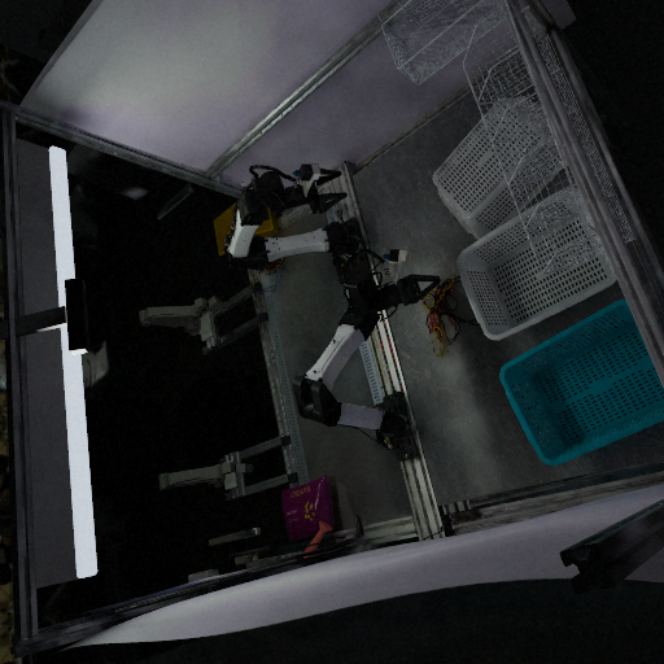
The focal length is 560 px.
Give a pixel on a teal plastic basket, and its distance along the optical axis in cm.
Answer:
(576,449), 127.7 cm

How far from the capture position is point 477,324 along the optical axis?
5.122ft

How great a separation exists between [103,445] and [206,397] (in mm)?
520

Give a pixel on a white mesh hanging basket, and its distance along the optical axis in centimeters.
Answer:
(409, 75), 139.2 centimeters

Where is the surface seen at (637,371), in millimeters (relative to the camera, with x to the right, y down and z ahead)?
(697, 90, 1285)

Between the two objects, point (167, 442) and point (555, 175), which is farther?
point (167, 442)

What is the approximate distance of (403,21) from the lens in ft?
4.610

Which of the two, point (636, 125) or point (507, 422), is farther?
point (636, 125)

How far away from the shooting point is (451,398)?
5.233 feet

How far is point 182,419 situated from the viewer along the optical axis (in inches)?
115.43

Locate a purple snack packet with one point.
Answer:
(309, 509)

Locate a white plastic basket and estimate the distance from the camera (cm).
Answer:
(501, 332), 143.5 cm

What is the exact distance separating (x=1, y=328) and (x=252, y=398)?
1.998 meters

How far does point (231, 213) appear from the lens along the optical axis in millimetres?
2219

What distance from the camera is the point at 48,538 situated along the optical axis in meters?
1.090

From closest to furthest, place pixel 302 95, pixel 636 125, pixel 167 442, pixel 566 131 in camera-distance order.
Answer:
pixel 566 131
pixel 302 95
pixel 636 125
pixel 167 442

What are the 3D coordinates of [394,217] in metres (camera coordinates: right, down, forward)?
(0.200, -0.366, 1.795)

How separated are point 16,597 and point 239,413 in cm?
162.9

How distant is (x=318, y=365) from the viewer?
139.0cm

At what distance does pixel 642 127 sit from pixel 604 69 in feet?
0.974

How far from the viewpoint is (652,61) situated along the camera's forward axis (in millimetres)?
2043
